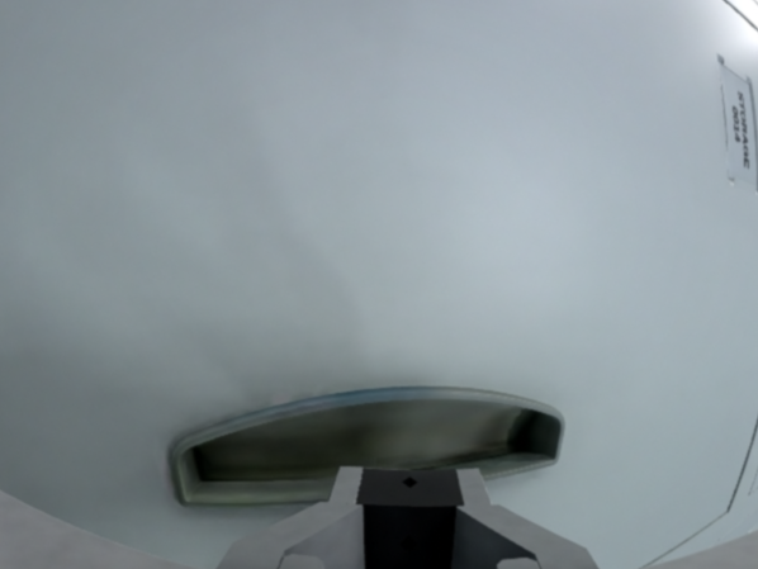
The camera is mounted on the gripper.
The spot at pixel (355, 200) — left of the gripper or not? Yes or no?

Yes

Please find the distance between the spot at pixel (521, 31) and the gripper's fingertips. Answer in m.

Roughly 0.123 metres

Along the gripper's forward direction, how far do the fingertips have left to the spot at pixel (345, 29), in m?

Roughly 0.007 metres

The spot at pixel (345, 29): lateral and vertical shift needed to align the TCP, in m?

0.015 metres to the left; 0.107 metres up

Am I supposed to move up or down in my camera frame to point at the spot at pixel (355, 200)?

Up

